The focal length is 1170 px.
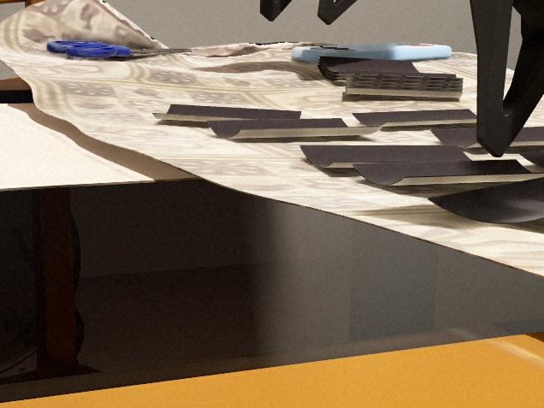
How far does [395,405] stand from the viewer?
0.801 feet

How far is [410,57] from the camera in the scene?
1.065 m

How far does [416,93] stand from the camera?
2.670ft

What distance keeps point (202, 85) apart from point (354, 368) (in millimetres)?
602

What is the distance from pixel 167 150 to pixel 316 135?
10.5 centimetres

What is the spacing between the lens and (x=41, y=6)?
1.017 m

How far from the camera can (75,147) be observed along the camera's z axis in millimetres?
608

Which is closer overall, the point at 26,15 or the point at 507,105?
the point at 507,105

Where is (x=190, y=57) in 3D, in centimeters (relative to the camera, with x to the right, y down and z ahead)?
(-7.3, -13.1, 104.7)

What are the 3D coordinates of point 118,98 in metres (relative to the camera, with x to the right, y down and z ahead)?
(-0.101, -0.069, 0.771)

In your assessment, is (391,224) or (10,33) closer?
(391,224)

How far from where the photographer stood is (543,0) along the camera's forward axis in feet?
1.431

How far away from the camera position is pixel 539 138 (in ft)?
2.085

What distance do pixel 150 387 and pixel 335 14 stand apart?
67.3cm

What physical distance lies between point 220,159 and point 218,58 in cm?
54.0

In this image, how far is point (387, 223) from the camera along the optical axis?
0.365m

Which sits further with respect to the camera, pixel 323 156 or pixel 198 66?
pixel 198 66
